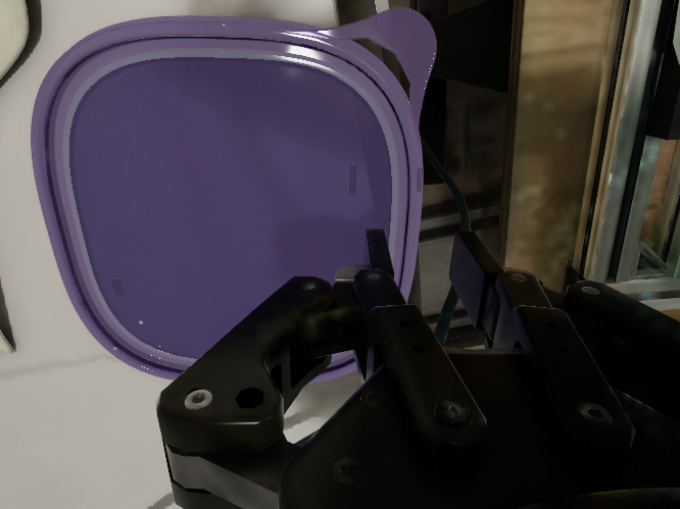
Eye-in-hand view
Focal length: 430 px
Comparing how far point 223,479 and point 559,144 are from the camera, the farther is point 559,144.
The vector from point 246,507 to point 506,390 has a length of 5.5 centimeters.
Point 533,339 lies at a distance from point 324,367 of about 5.9 centimeters.
Point 587,379 and point 559,144 sit about 35.2 centimeters from each other.
Point 533,339 is at a depth of 9.3 centimeters.
Looking through the camera, point 324,367 is about 12.7 centimeters away.
